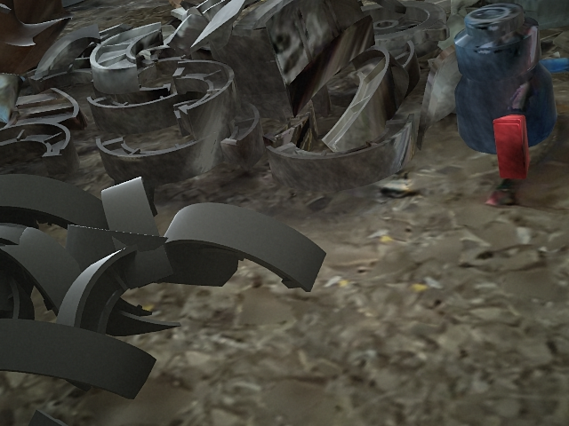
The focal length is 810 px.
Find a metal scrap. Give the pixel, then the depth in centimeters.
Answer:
[337, 27], 74.2 centimeters

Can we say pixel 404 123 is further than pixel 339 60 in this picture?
No

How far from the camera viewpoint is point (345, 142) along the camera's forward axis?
0.674 m

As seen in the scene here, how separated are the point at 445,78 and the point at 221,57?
21.9 centimetres

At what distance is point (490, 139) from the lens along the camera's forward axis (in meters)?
0.636

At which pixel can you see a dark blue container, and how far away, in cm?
(492,79), 61.4 cm

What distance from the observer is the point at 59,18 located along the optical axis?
1092mm

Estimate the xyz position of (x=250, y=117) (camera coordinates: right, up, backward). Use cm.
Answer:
(-3.2, 8.9, -75.7)

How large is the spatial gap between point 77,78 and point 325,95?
0.343 metres

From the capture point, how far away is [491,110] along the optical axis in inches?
24.47

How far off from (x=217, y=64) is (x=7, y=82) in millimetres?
263

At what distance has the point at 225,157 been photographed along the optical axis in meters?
0.714

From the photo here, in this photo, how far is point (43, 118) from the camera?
87.3 cm

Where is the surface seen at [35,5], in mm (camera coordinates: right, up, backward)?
(-336, 279, -1089)

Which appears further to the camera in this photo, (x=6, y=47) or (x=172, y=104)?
(x=6, y=47)

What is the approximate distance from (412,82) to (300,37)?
0.385 feet

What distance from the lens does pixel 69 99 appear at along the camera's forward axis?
87.6cm

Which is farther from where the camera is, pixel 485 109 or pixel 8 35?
pixel 8 35

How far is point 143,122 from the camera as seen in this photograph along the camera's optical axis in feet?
2.661
